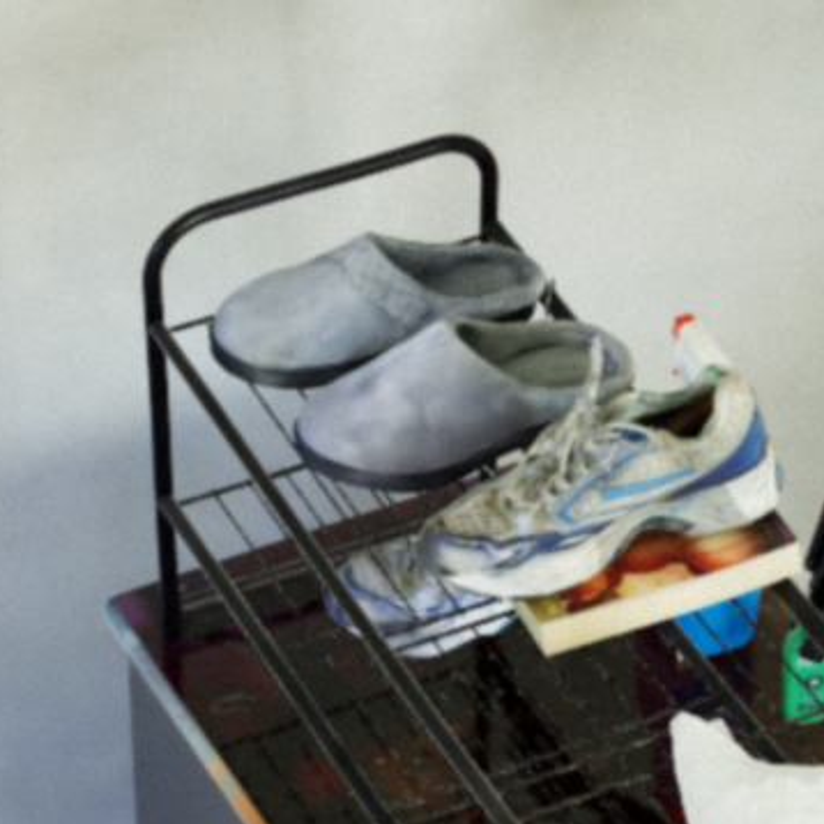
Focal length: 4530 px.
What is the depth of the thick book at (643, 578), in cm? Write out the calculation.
Real span ≈ 20.8 cm
Edge pixels: (522, 619), (791, 529)
Span in pixels = √((791 − 522)² + (619 − 529)²) = 284 px
Distance = focal length × real span / span in pixels = 4530 × 20.8 / 284 = 331.8 cm
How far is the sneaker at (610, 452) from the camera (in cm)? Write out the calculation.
Real span ≈ 24.4 cm
Edge pixels: (430, 518), (757, 399)
Span in pixels = √((757 − 430)² + (518 − 399)²) = 348 px
Distance = focal length × real span / span in pixels = 4530 × 24.4 / 348 = 317.6 cm
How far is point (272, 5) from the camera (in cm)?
370.6
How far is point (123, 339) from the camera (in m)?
3.846
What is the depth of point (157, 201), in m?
3.773
